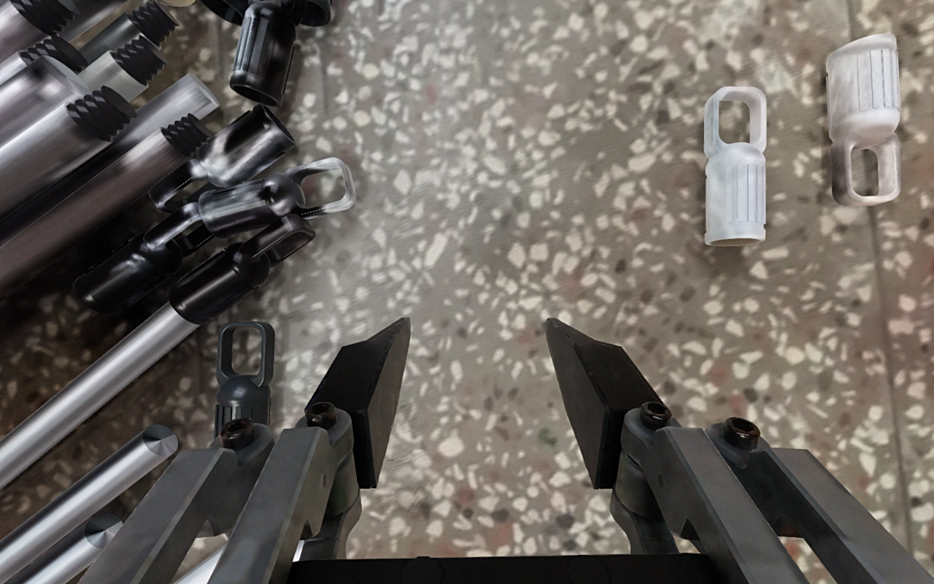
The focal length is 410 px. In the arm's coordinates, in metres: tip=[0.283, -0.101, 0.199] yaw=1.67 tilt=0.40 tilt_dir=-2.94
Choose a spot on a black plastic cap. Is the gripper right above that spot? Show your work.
Black plastic cap: pixel (210, 279)
Spot straight below the gripper: (480, 316)
Gap right in the picture ≈ -0.146 m
Gap up in the picture ≈ 0.021 m
Picture right, in the arm's axes = (cos(yaw), sin(yaw)) = (cos(1.67), sin(1.67)) = (-0.099, 0.995)
Picture up, in the arm's axes = (-sin(yaw), cos(yaw)) = (-0.995, -0.099)
Move = gap right × picture right + gap up × picture up = -0.146 × (-0.099, 0.995) + 0.021 × (-0.995, -0.099) = (-0.006, -0.147) m
New position = tip + move = (0.283, -0.101) + (-0.006, -0.147) = (0.277, -0.248) m
Length of the move = √((-0.006)² + (-0.147)²) = 0.147 m
Lined up (within 0.02 m)? 0.147 ≥ 0.02, so no
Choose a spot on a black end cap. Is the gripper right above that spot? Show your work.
Black end cap: pixel (238, 396)
Spot straight below the gripper: (480, 316)
Gap right in the picture ≈ -0.129 m
Gap up in the picture ≈ -0.042 m
Picture right, in the arm's axes = (cos(yaw), sin(yaw)) = (cos(1.67), sin(1.67)) = (-0.099, 0.995)
Picture up, in the arm's axes = (-sin(yaw), cos(yaw)) = (-0.995, -0.099)
Move = gap right × picture right + gap up × picture up = -0.129 × (-0.099, 0.995) + (-0.042) × (-0.995, -0.099) = (0.055, -0.124) m
New position = tip + move = (0.283, -0.101) + (0.055, -0.124) = (0.338, -0.225) m
Length of the move = √(0.055² + (-0.124)²) = 0.136 m
Lined up (within 0.02 m)? 0.136 ≥ 0.02, so no
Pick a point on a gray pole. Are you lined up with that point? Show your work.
Gray pole: pixel (60, 424)
Spot straight below the gripper: (480, 316)
Gap right in the picture ≈ -0.237 m
Gap up in the picture ≈ -0.061 m
Picture right, in the arm's axes = (cos(yaw), sin(yaw)) = (cos(1.67), sin(1.67)) = (-0.099, 0.995)
Picture up, in the arm's axes = (-sin(yaw), cos(yaw)) = (-0.995, -0.099)
Move = gap right × picture right + gap up × picture up = -0.237 × (-0.099, 0.995) + (-0.061) × (-0.995, -0.099) = (0.084, -0.230) m
New position = tip + move = (0.283, -0.101) + (0.084, -0.230) = (0.367, -0.331) m
Length of the move = √(0.084² + (-0.230)²) = 0.245 m
Lined up (within 0.02 m)? 0.245 ≥ 0.02, so no
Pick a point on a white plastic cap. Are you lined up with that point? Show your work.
White plastic cap: pixel (865, 106)
Spot straight below the gripper: (480, 316)
Gap right in the picture ≈ 0.198 m
Gap up in the picture ≈ 0.110 m
Picture right, in the arm's axes = (cos(yaw), sin(yaw)) = (cos(1.67), sin(1.67)) = (-0.099, 0.995)
Picture up, in the arm's axes = (-sin(yaw), cos(yaw)) = (-0.995, -0.099)
Move = gap right × picture right + gap up × picture up = 0.198 × (-0.099, 0.995) + 0.110 × (-0.995, -0.099) = (-0.129, 0.186) m
New position = tip + move = (0.283, -0.101) + (-0.129, 0.186) = (0.154, 0.085) m
Length of the move = √((-0.129)² + 0.186²) = 0.226 m
Lined up (within 0.02 m)? 0.226 ≥ 0.02, so no
